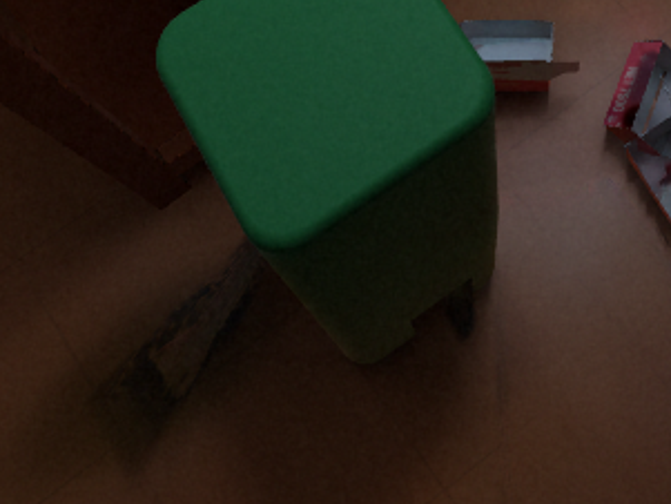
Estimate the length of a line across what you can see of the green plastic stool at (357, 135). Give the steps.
True span ~ 29.4 cm
Endpoints: (236, 216), (479, 54)
Span in pixels = sqrt((479 - 236)**2 + (216 - 54)**2) = 292 px
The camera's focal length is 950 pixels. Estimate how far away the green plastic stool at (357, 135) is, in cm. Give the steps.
Distance = focal length * true span / span in pixels = 950 * 29.4 / 292 = 95.7 cm
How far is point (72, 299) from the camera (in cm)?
173.8
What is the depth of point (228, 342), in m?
1.69
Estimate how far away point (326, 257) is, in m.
1.01
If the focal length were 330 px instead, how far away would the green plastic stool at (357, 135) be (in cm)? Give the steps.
Distance = focal length * true span / span in pixels = 330 * 29.4 / 292 = 33.2 cm
